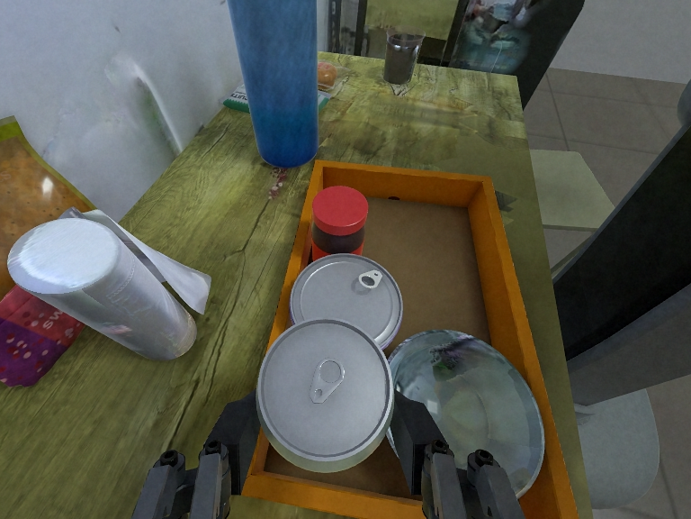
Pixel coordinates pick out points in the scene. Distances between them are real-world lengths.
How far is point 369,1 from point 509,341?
3.846 feet

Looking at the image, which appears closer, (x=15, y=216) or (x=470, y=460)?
(x=470, y=460)

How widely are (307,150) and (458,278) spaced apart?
0.296 meters

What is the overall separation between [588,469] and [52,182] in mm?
1068

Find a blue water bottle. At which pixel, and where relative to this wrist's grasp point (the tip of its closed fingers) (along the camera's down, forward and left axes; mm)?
(282,81), offset (-295, 198, 70)

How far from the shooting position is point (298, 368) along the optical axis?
12.5 cm

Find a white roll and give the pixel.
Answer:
[83, 259]

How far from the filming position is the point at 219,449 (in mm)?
94

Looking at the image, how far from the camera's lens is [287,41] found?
333mm

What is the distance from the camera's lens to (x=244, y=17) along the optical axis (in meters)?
0.313

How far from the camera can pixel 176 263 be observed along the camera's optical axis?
0.951 feet

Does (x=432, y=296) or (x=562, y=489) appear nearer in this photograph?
(x=562, y=489)

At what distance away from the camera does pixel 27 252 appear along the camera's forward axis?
184mm

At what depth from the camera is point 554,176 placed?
3.353ft

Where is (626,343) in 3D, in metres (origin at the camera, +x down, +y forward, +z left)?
(0.120, 0.456, -0.397)

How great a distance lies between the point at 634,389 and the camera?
565 mm

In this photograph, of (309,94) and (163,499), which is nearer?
(163,499)

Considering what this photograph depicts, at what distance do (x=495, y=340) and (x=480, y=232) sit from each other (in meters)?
0.139

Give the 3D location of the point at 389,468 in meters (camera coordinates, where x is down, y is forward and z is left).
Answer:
(0.183, 0.262, -0.036)
